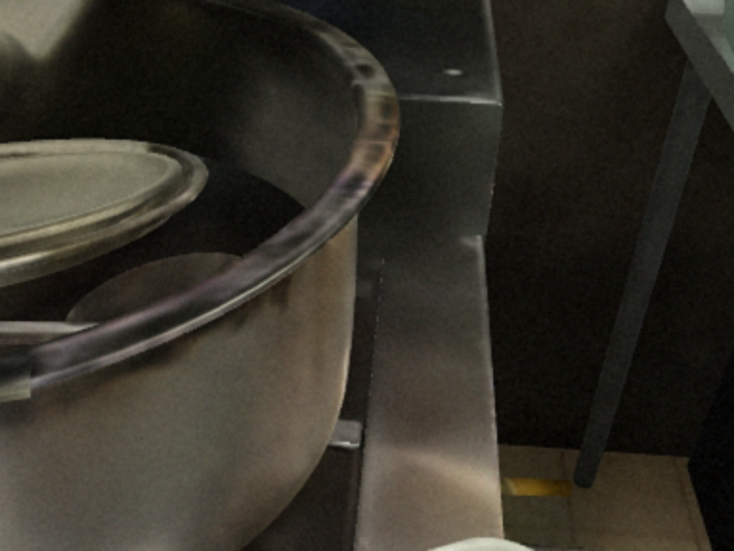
**Question:** Pixel [25, 484] vs pixel [446, 498]: is the first one farther from the camera? Answer yes or no.
**Answer:** no

**Question:** I'd like the distance from the camera to pixel [215, 178]. Answer in inches.
**Answer:** 19.6 inches

**Question:** Say the depth of pixel [499, 96]. Answer in inches.
**Answer:** 21.2 inches

**Question:** How far back from the lens is pixel [111, 117], in inches?
**Answer:** 20.7 inches

**Question:** Is pixel [264, 184] in front of pixel [280, 240], as seen from the camera? Answer yes or no.
**Answer:** no

**Question:** Pixel [25, 484] is how far from pixel [446, 498], in inches?
**Answer:** 8.4 inches

